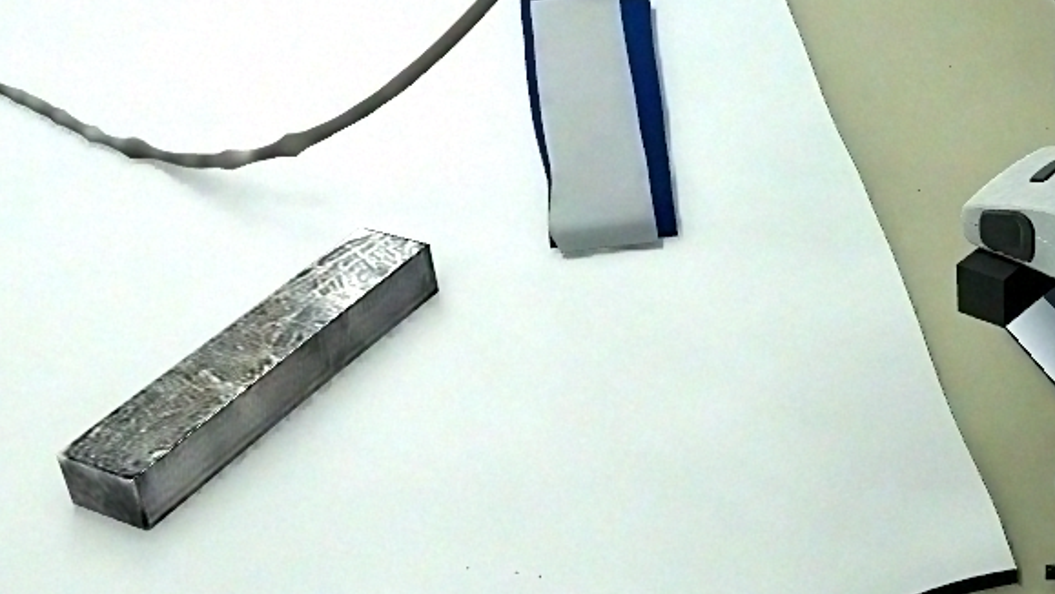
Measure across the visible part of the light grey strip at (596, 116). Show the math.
Actual size ≈ 9.1 cm
Endpoints: (534, 124), (663, 109)
Size in the image = sqrt((663 - 534)^2 + (124 - 109)^2) = 130 px
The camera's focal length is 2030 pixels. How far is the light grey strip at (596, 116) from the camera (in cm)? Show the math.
Distance = focal length * actual size / size in the image = 2030 * 9.1 / 130 = 142.1 cm
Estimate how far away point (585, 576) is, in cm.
102.8
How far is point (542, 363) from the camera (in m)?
1.191
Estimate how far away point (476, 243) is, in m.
1.313
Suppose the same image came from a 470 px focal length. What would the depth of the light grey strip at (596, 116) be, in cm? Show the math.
Distance = focal length * actual size / size in the image = 470 * 9.1 / 130 = 32.9 cm
